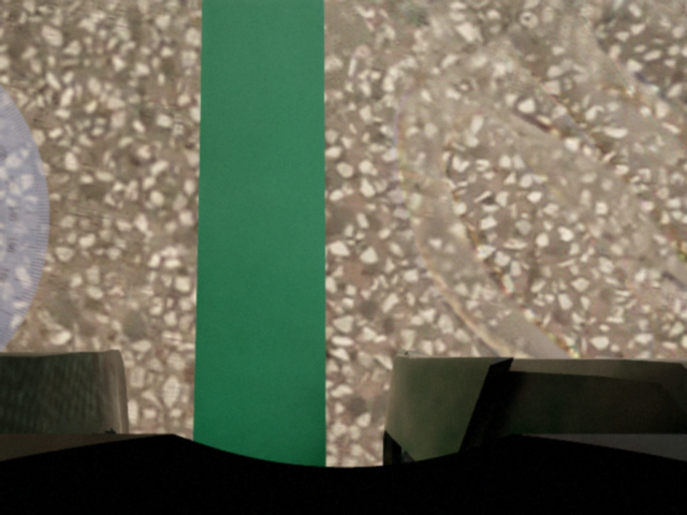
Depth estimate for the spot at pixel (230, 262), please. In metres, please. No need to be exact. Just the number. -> 0.10
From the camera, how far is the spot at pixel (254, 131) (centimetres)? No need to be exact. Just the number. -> 10
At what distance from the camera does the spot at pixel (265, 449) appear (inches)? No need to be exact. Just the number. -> 4
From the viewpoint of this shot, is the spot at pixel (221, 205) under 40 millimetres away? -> No
